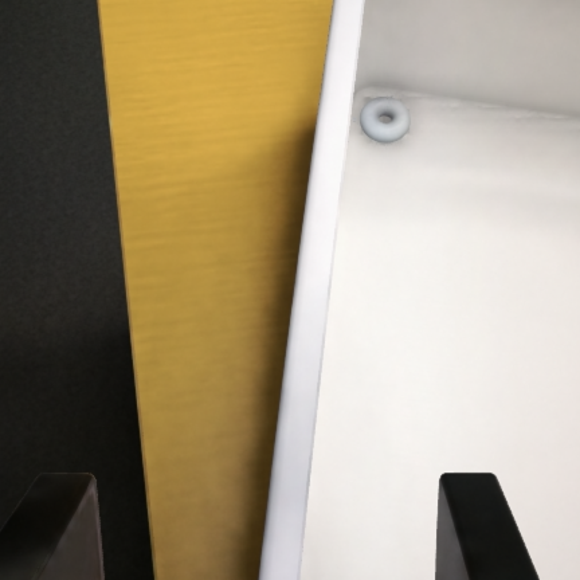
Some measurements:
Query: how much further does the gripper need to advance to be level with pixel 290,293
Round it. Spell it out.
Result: Twenty-two centimetres.
